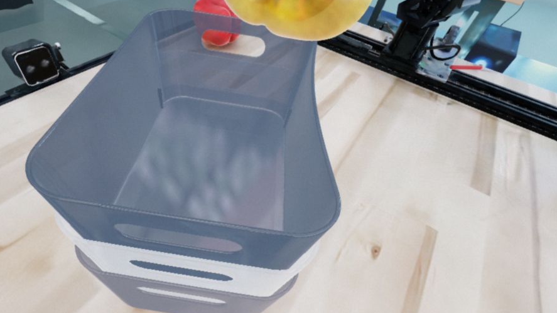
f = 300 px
Which one's further back, the spot at (419, 106) or the grey basket seen at (235, 308)? -> the spot at (419, 106)
how far past the spot at (105, 294) is the spot at (384, 137), depth-wise -> 21.8cm
Report the depth difference of the spot at (505, 151) with respect to the spot at (474, 295). -> 17.3cm
what is distance of the spot at (350, 113) to the camera -> 46.4cm
how far away is the spot at (392, 194) from the camera in this shot -> 36.7cm
how far apart the grey basket seen at (235, 308) and the spot at (392, 194) -> 24.2cm
Give an estimate of the distance between the spot at (474, 295) and the spot at (505, 151). -> 25.9cm
